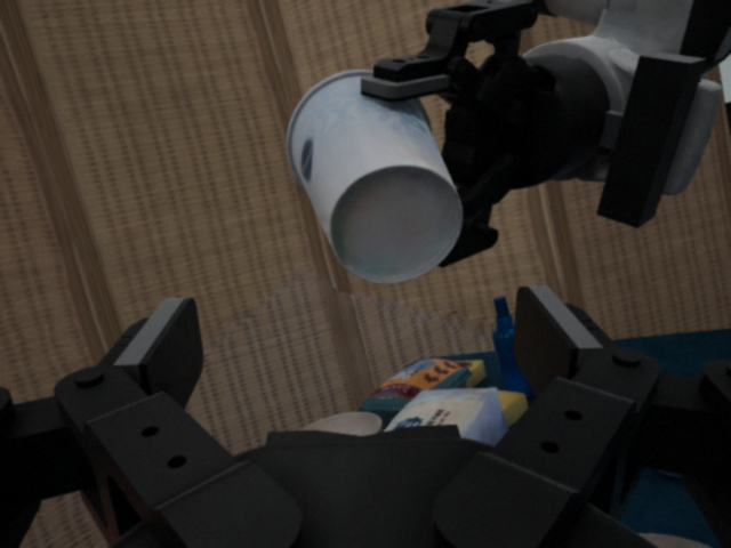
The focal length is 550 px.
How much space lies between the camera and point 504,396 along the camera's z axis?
2.412ft

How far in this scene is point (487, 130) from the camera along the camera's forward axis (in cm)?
28.9

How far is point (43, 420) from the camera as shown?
0.328 feet

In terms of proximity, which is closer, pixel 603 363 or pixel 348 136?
pixel 603 363

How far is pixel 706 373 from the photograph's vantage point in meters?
0.100

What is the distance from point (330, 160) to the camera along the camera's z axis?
8.60 inches

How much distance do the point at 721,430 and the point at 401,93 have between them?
175 mm

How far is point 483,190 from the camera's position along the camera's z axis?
29.8 centimetres

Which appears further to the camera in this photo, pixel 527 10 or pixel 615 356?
pixel 527 10

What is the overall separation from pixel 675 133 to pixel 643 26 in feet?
0.333

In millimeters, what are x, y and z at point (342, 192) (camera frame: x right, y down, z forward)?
(-8, -29, 200)

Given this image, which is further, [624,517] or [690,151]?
[624,517]

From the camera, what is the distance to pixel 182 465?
0.247 feet

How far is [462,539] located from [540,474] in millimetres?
17

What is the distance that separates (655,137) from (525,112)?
0.233 ft

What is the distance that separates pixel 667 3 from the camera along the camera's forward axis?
0.340 m

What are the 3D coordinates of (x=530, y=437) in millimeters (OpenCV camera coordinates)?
(23, 23, 77)
